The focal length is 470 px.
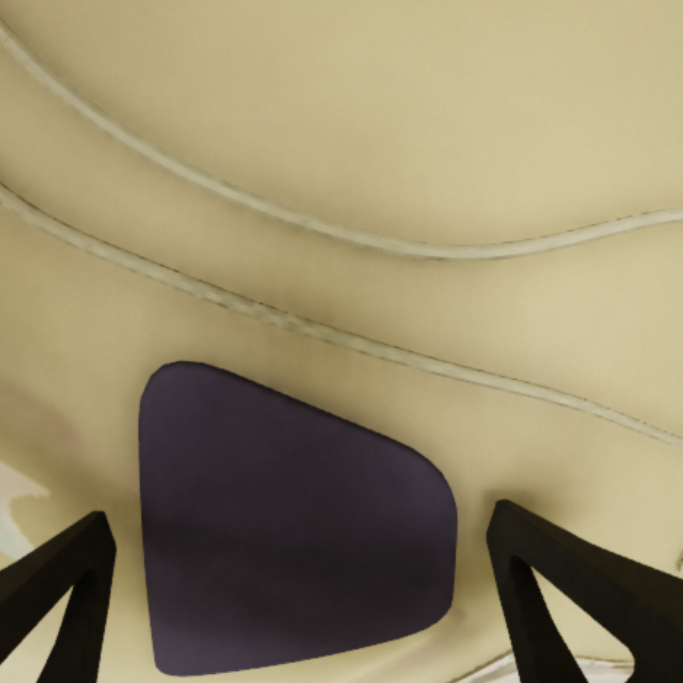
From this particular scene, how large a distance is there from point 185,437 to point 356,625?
0.315 feet

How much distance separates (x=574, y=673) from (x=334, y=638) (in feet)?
0.297

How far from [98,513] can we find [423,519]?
3.28 inches

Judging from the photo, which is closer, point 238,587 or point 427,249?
point 427,249

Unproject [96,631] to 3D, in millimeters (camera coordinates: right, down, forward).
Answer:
(-56, 67, 83)

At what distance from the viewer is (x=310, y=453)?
103mm

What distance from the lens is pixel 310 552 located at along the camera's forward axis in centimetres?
11.9

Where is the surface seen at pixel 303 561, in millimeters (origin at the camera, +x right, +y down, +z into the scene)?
(-10, 61, 120)

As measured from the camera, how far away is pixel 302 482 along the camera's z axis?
107mm

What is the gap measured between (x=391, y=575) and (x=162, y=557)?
68 millimetres

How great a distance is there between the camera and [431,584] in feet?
0.435

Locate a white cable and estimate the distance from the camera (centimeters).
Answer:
(44, 72), 6.1 centimeters

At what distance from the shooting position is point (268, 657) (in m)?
0.147

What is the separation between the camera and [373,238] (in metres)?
0.083

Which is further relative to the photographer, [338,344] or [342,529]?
[342,529]

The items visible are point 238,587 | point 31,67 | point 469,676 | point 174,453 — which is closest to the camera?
point 31,67

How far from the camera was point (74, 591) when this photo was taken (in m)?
0.085

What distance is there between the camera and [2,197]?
69 mm
